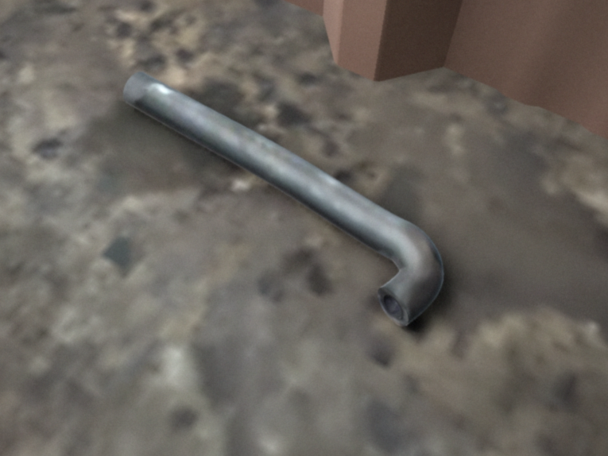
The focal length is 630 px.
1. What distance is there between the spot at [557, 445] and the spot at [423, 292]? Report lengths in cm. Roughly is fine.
7
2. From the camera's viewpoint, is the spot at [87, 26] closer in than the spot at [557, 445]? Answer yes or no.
No.
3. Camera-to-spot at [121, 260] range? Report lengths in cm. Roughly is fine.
27
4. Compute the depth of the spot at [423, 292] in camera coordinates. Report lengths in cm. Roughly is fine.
25
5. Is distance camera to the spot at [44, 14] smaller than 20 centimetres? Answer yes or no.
No.
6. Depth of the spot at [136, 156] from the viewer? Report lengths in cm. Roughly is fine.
30
